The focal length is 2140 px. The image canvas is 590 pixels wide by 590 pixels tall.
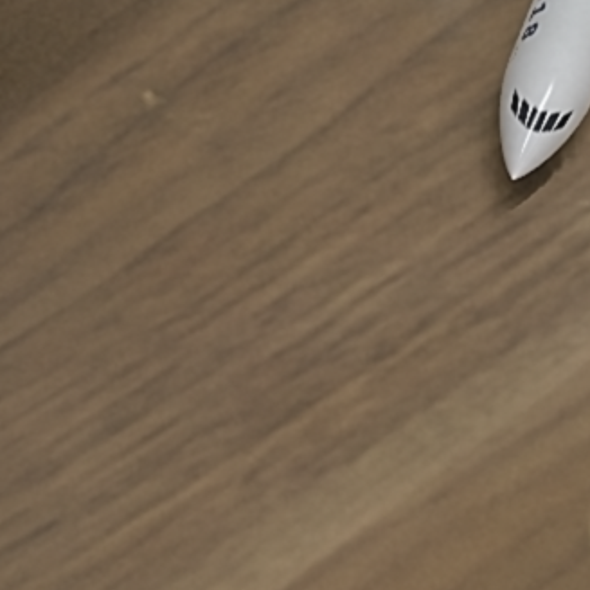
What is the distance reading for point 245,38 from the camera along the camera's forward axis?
1.182ft

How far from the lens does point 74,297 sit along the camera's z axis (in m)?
0.327

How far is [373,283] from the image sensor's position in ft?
1.106

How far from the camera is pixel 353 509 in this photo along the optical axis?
1.033 ft

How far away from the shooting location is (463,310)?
0.337m

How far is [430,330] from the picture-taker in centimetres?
33.4

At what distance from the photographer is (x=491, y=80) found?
363 mm

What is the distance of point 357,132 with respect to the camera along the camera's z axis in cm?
35.3
